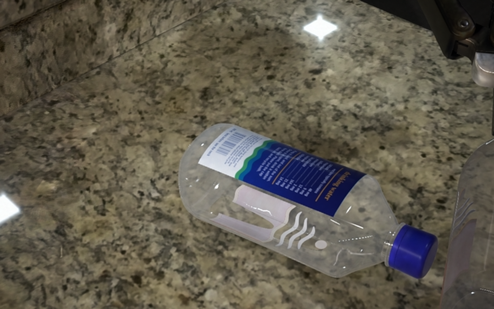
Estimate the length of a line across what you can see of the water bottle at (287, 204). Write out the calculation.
Actual size ≈ 7.0 cm
Opposite edges: (270, 249), (308, 153)
Apparent size = √((308 - 270)² + (249 - 153)²) = 103 px
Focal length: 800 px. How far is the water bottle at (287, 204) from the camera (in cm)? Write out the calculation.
Depth = focal length × actual size / apparent size = 800 × 7.0 / 103 = 54.4 cm
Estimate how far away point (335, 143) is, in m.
0.655
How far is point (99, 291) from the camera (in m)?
0.544
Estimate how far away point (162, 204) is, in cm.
60.8
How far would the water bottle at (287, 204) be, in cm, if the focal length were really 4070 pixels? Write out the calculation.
Depth = focal length × actual size / apparent size = 4070 × 7.0 / 103 = 276.6 cm
